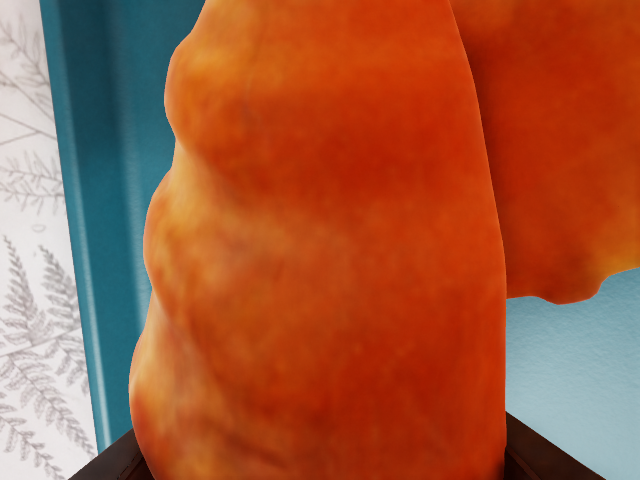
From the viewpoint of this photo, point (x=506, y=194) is 3.7 inches away.
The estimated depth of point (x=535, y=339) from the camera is 5.5 inches.
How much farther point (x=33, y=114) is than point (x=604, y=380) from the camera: 1.1 inches.
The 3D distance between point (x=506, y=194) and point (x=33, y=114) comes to 5.3 inches.
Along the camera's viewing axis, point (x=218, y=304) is 2.5 inches out.
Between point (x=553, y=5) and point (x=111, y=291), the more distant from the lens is point (x=111, y=291).
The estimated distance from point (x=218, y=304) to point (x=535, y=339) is 3.9 inches.
